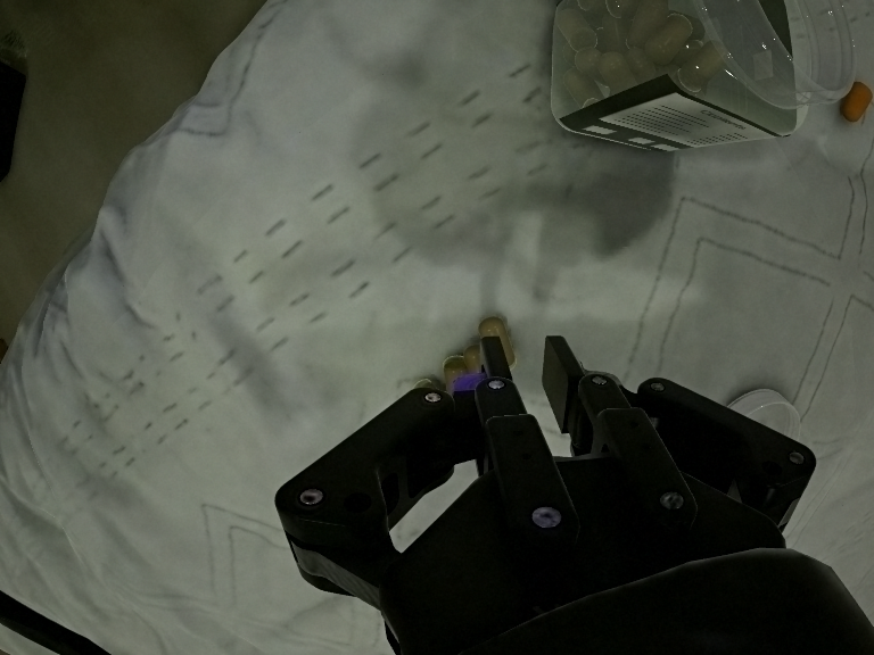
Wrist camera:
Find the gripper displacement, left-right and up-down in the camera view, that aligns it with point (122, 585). left by 30.3 centimetres / down by 22.8 centimetres
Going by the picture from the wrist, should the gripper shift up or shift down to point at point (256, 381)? down
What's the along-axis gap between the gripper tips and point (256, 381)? 1.8 centimetres
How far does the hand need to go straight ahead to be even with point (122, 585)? 1.1 centimetres
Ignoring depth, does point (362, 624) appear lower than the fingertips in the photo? yes
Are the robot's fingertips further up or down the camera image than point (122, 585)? up
